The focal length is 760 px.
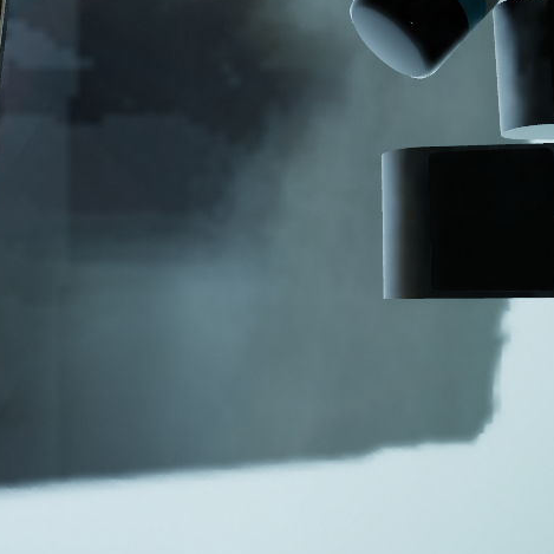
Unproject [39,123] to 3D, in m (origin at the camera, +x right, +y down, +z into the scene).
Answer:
(-0.052, -0.034, 0.170)

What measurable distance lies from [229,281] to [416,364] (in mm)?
64

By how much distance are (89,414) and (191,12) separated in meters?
0.098

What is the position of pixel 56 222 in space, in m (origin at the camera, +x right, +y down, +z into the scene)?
(-0.049, -0.013, 0.176)

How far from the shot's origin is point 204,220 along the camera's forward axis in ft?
0.621

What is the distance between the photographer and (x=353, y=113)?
19.7cm

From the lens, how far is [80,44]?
0.553ft

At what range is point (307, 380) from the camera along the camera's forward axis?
211mm

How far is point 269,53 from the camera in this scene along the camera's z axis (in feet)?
0.606

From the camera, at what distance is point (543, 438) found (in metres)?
0.249

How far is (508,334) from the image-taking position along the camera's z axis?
9.21 inches

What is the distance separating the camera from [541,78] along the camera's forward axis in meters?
0.120

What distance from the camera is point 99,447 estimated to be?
0.194 metres

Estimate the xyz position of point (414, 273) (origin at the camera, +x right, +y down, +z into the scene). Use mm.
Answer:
(20, -1, 112)
